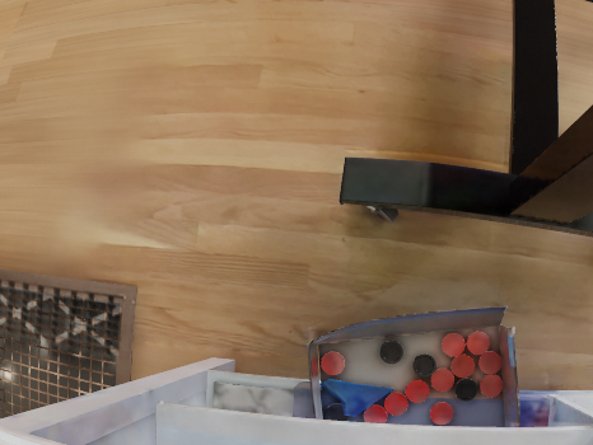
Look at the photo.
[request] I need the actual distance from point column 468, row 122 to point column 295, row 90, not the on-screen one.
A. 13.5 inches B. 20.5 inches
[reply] A
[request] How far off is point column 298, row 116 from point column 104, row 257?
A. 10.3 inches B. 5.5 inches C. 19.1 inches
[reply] C
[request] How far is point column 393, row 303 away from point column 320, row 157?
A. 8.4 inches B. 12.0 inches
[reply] B
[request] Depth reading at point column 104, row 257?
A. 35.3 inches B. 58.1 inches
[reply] A
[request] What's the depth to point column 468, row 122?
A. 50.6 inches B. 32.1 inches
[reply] B
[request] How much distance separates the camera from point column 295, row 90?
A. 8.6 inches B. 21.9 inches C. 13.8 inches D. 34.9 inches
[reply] D
